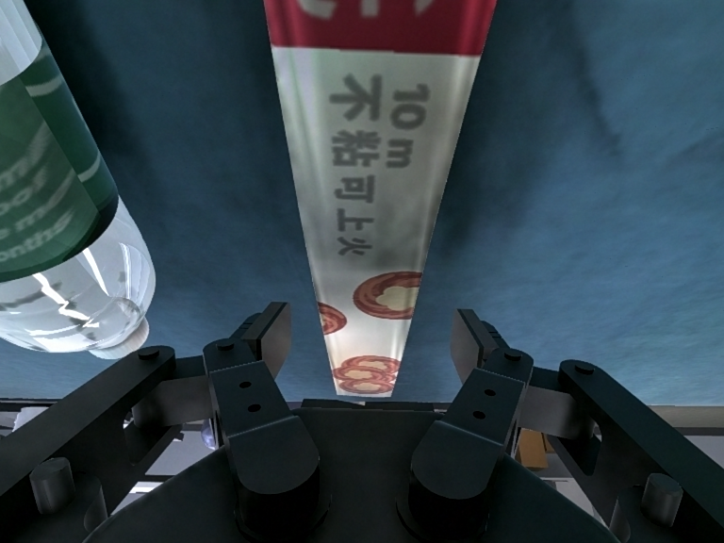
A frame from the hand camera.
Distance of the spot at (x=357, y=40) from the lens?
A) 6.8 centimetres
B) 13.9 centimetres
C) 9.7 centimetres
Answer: A
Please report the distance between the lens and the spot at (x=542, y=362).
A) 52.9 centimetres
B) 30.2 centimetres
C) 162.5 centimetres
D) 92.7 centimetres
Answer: B
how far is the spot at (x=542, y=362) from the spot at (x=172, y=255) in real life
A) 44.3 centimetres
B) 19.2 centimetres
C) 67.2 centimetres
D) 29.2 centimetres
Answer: D
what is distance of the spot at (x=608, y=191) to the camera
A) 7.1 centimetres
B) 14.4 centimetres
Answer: B
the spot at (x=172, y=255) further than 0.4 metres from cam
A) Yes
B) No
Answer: B
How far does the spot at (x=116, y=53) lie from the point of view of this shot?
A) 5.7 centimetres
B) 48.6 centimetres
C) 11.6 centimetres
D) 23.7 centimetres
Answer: C
